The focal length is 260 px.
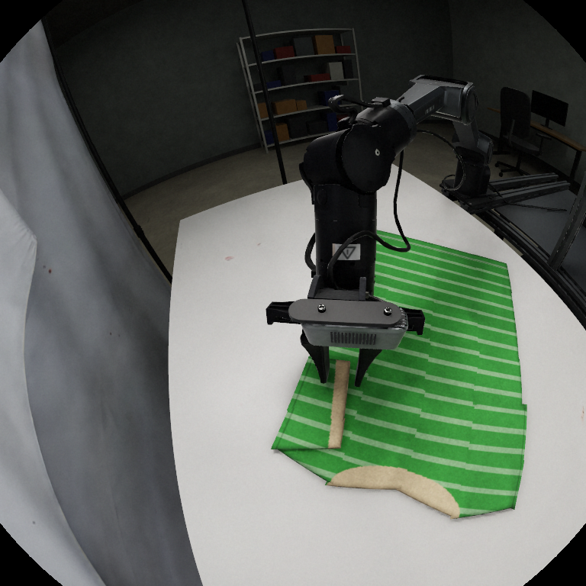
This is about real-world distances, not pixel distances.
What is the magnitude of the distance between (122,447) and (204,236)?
22.37 inches

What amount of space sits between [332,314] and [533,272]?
19.49 inches

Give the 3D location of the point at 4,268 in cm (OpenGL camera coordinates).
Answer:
(-52.0, 4.3, -24.9)

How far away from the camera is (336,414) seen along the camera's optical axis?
272 mm

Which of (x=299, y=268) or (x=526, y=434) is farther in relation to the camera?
(x=299, y=268)

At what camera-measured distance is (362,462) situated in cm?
23.3

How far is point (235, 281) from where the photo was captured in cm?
46.7

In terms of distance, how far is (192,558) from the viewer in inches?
15.61

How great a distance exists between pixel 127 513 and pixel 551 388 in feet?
2.693

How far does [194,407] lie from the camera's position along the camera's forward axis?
0.313 meters

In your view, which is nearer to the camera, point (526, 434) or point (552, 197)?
point (526, 434)

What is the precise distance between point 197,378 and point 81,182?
0.727m

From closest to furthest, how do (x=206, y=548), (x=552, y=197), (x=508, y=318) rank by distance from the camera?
(x=206, y=548), (x=508, y=318), (x=552, y=197)

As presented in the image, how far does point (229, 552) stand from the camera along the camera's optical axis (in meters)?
0.177

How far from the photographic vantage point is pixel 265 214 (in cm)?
61.4

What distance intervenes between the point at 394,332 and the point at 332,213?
0.105 m

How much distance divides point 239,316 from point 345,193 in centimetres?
28.0

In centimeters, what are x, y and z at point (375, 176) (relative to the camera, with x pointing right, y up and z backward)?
(6.7, 9.4, -18.6)

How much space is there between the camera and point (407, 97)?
214 millimetres

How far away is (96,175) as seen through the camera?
63.9 cm

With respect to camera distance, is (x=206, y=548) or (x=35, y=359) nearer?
(x=206, y=548)

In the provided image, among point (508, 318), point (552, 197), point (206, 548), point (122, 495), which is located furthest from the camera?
point (552, 197)

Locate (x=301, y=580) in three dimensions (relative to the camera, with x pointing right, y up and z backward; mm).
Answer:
(9, -305, -148)
